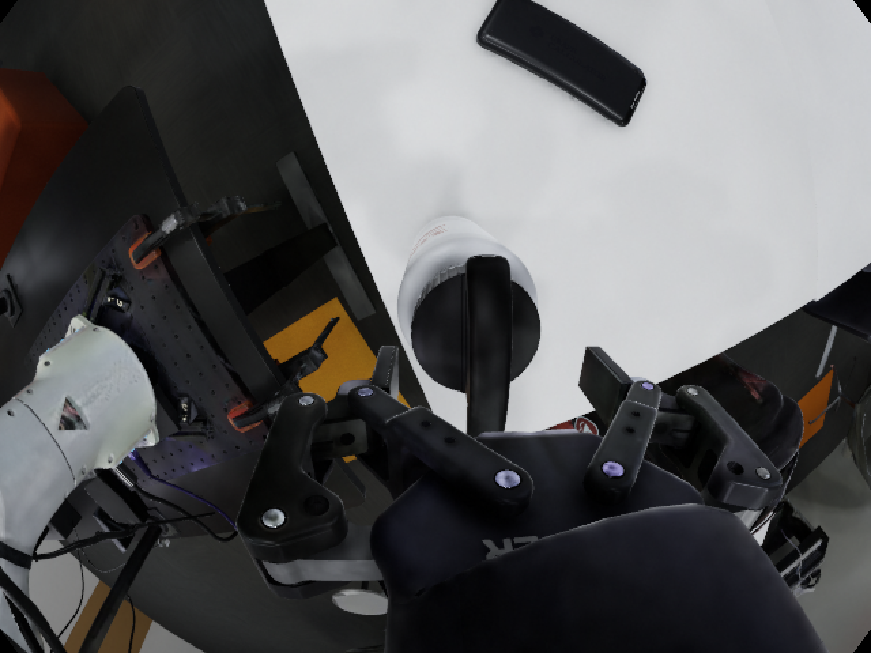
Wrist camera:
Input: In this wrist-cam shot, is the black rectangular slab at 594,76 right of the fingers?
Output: Yep.
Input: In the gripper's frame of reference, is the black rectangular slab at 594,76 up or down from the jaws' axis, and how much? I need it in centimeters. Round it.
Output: Up 22 centimeters.
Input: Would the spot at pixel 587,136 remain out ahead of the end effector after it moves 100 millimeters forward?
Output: Yep.
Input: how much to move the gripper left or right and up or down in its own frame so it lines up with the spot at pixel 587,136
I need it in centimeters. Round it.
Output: Right 15 centimeters; up 15 centimeters.
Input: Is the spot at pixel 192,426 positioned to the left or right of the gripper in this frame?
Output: Left.
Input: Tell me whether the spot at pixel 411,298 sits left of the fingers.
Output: Yep.
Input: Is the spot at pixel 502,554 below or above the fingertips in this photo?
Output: Below.
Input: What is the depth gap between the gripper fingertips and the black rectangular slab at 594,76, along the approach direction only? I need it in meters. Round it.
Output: About 0.23 meters.
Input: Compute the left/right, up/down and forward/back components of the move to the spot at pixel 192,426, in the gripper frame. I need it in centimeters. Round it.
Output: Left 31 centimeters; down 16 centimeters; forward 13 centimeters.
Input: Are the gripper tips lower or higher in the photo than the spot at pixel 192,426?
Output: Higher.
